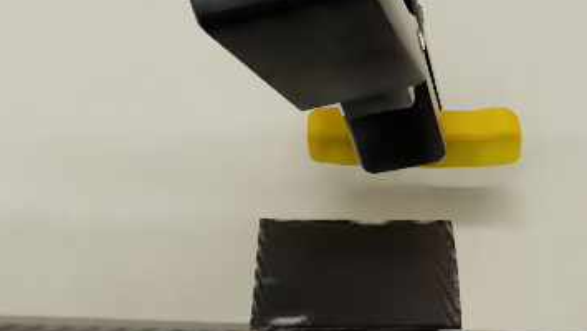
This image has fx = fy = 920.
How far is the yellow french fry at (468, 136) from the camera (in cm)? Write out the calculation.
Real size ≈ 1.4 cm
Edges: (468, 111), (470, 166)
Apparent size = √((470 − 468)² + (166 − 111)²) = 55 px
Distance from the camera = focal length × real size ÷ apparent size = 920 × 1.4 ÷ 55 = 23.4 cm
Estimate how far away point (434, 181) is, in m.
0.250
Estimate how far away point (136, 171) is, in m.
0.258
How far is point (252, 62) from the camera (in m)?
0.154
